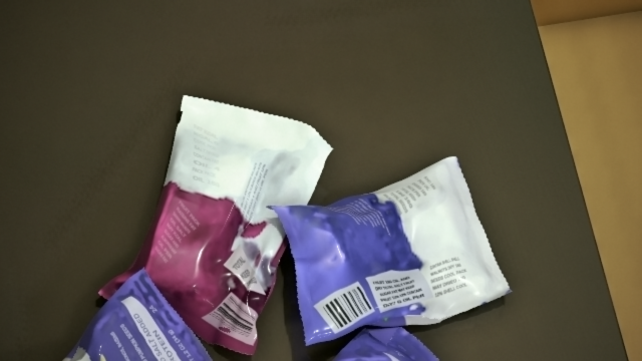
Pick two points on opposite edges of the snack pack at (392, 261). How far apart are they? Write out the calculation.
Physical span ≈ 6.5 cm
Opposite edges: (373, 191), (409, 324)
Apparent span = √((409 - 373)² + (324 - 191)²) = 138 px
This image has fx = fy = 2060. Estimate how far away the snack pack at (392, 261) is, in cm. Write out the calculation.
Distance from the camera = focal length · physical span / apparent span = 2060 · 6.5 / 138 = 97.0 cm
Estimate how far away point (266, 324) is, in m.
0.93
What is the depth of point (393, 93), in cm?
98.5
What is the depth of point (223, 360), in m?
0.92
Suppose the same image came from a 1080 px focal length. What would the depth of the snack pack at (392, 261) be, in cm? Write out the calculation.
Distance from the camera = focal length · physical span / apparent span = 1080 · 6.5 / 138 = 50.9 cm
